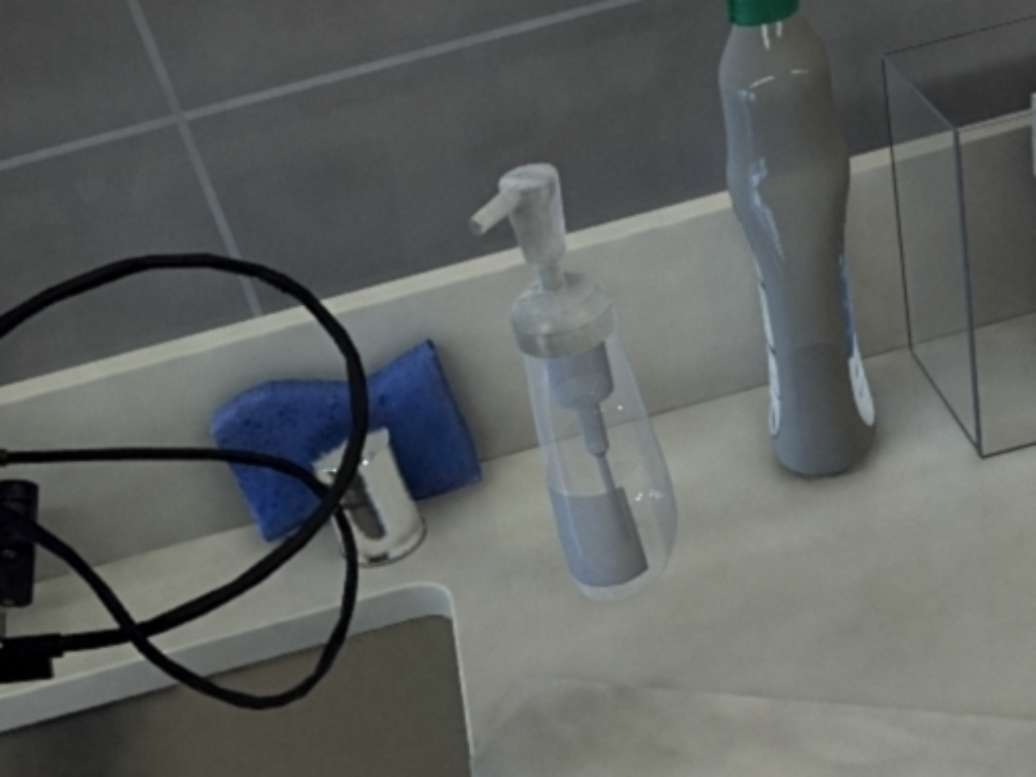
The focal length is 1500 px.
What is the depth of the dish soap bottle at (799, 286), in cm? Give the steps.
True span ≈ 20.1 cm
Edge pixels: (773, 22), (818, 475)
Apparent span = √((818 - 773)² + (475 - 22)²) = 455 px
Depth = focal length · true span / apparent span = 1500 · 20.1 / 455 = 66.3 cm
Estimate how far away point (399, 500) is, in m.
0.71
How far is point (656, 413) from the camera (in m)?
0.78
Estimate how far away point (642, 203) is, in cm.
72.8
